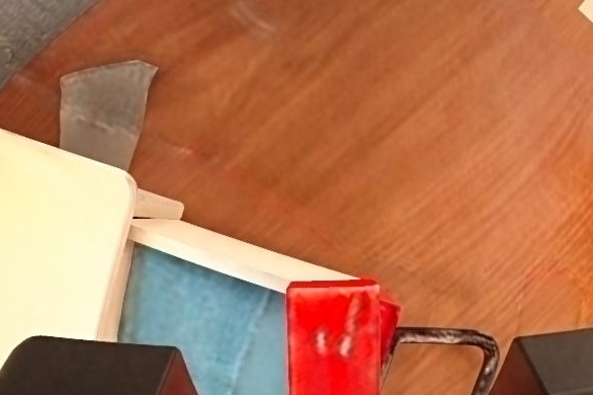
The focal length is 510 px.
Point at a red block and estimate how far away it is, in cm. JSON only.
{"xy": [317, 309], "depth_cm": 14.3}
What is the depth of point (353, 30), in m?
0.28
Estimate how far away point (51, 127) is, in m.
0.28
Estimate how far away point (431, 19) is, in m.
0.29
